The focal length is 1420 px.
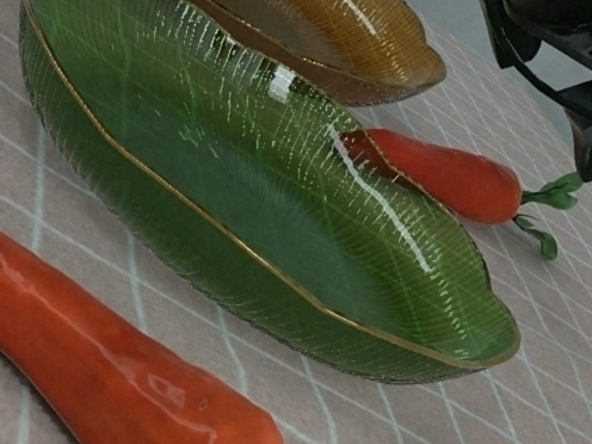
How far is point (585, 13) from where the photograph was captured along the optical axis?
0.709 meters

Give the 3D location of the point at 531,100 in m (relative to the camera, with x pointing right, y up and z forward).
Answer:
(0.223, 0.115, 1.376)

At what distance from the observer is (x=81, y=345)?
37.4 cm

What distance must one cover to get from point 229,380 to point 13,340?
103mm

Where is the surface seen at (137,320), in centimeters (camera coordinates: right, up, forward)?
(-5.1, -3.2, 45.8)

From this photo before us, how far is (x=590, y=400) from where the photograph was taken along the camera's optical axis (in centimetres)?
72.2

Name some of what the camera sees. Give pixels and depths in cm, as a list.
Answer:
- green plate [252, 184]: 64.0 cm
- orange carrot [80, 343]: 37.4 cm

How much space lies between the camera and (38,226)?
473mm

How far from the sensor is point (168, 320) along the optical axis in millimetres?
476

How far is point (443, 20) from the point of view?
168.6 cm

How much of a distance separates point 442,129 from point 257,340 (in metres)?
0.517

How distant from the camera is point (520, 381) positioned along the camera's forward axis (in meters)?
0.675

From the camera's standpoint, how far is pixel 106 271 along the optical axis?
0.480m
